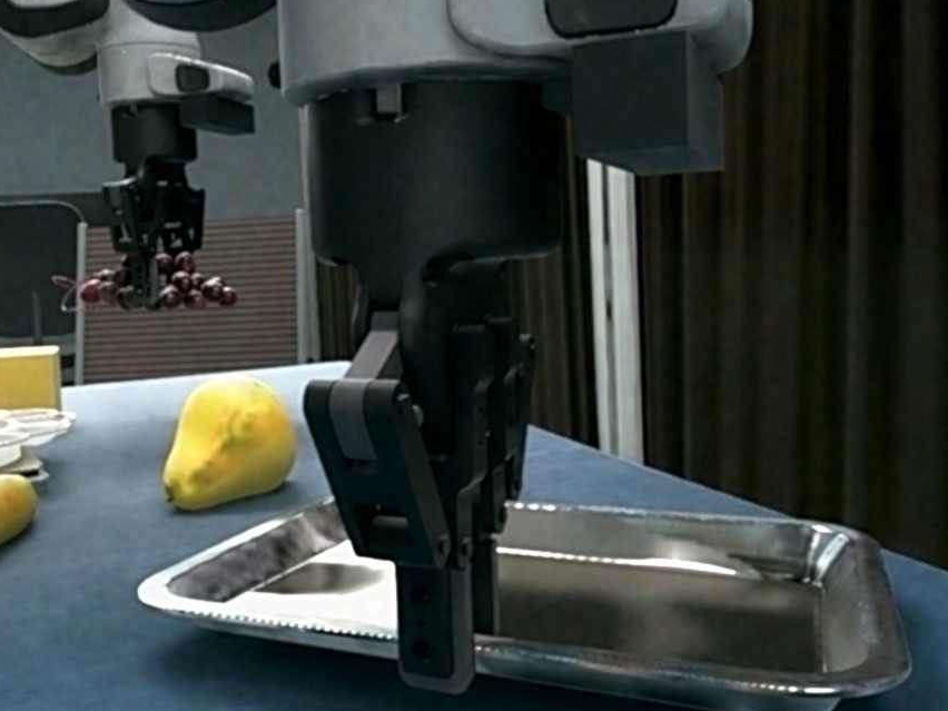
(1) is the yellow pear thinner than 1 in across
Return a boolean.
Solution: false
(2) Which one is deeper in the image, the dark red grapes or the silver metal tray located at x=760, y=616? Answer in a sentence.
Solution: The dark red grapes, it's more distant.
